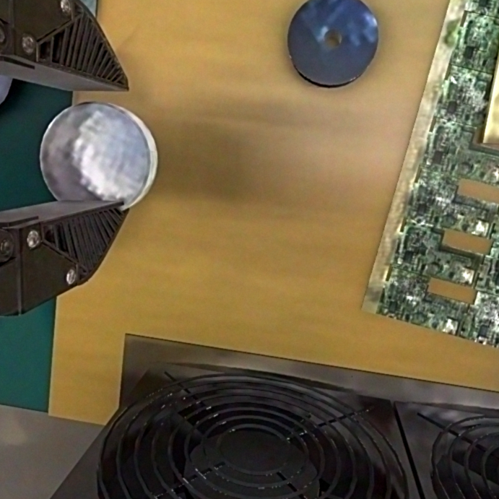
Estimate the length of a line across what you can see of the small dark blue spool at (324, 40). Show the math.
Real size: about 4.0 cm
Opposite edges: (287, 40), (378, 40)
Size in pixels = 378 - 287 = 91 px
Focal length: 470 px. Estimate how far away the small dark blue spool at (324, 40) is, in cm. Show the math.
Distance from the camera = focal length * real size / size in pixels = 470 * 4.0 / 91 = 20.7 cm
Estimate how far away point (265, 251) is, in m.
0.237
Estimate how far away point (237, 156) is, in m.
0.235
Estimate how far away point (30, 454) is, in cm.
26.3
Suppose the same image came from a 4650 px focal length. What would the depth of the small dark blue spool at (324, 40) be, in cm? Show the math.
Distance from the camera = focal length * real size / size in pixels = 4650 * 4.0 / 91 = 204.4 cm
